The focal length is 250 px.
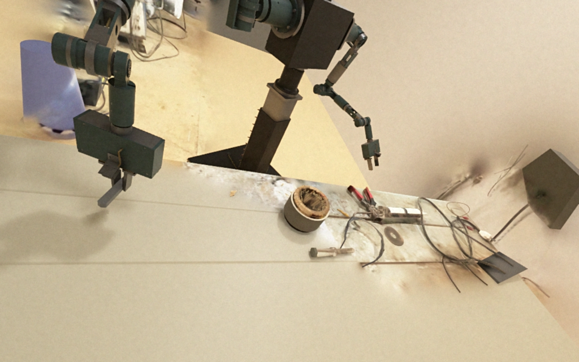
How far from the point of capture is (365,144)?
1460 millimetres

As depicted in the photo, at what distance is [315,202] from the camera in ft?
2.84

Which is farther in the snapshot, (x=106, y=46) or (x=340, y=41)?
(x=340, y=41)

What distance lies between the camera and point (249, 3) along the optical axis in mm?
784

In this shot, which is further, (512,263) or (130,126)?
(512,263)

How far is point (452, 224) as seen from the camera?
3.978 ft

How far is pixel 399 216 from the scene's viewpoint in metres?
1.07

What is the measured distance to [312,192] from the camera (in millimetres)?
855

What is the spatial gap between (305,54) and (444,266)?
1.06m

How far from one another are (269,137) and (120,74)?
100.1cm

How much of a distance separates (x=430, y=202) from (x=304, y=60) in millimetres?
970

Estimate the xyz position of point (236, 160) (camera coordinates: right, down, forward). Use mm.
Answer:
(-386, -147, 1810)

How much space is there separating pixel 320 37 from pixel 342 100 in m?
0.52

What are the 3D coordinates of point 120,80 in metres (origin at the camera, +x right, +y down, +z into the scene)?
(-0.282, -0.168, 0.412)

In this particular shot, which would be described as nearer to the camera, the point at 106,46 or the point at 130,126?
the point at 106,46

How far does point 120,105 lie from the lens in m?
0.44

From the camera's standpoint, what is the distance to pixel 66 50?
1.191 ft
